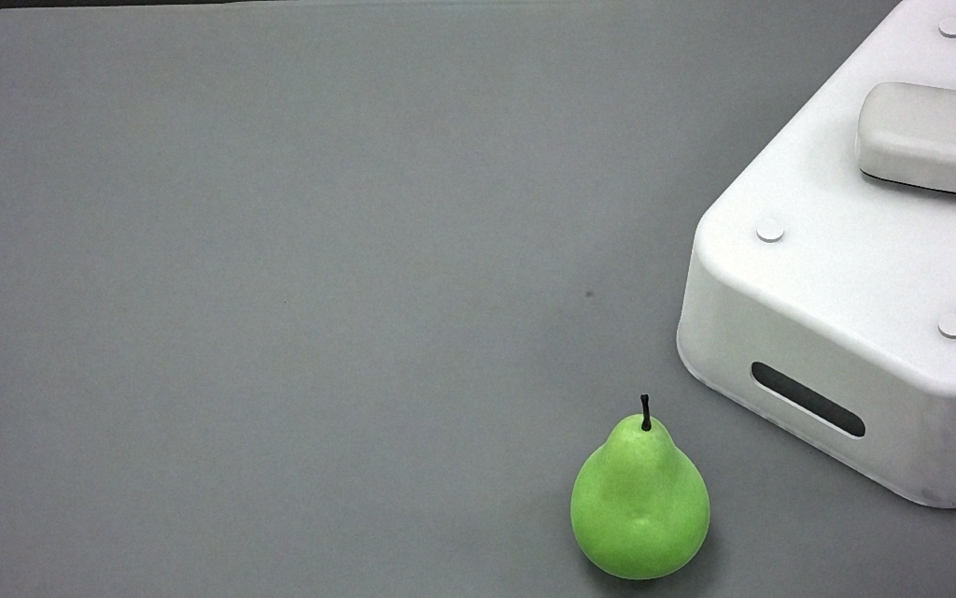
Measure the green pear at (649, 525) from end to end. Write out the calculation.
Real size ≈ 7.2 cm
Edge pixels: (598, 447), (678, 568)
Size in pixels = √((678 - 598)² + (568 - 447)²) = 145 px
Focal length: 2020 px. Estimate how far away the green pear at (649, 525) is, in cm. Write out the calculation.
Distance = focal length × real size / size in pixels = 2020 × 7.2 / 145 = 100.3 cm
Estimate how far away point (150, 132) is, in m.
1.259
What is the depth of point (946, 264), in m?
1.035
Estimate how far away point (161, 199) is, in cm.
122.3
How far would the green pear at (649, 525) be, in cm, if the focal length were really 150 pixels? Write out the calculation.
Distance = focal length × real size / size in pixels = 150 × 7.2 / 145 = 7.4 cm
